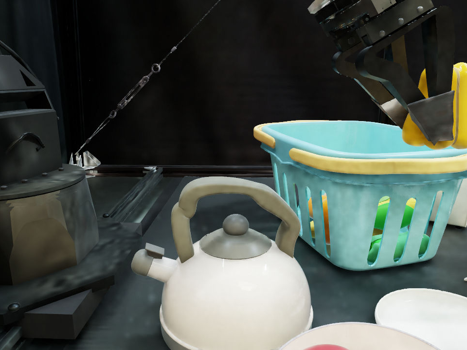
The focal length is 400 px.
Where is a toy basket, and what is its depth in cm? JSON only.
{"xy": [350, 170], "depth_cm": 35.1}
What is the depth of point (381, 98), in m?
0.313
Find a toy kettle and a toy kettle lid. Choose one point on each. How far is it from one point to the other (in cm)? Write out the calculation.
Toy kettle: pixel (269, 291), depth ~ 28.1 cm
Toy kettle lid: pixel (256, 244), depth ~ 30.4 cm
Offset in the image plane ~ 3.0 cm
Depth offset = 30.4 - 28.1 = 2.3 cm
Distance = sqrt(offset in the image plane**2 + depth offset**2) = sqrt(3.0**2 + 2.3**2) = 3.8 cm
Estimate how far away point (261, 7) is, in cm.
73.3
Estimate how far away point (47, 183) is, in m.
0.346
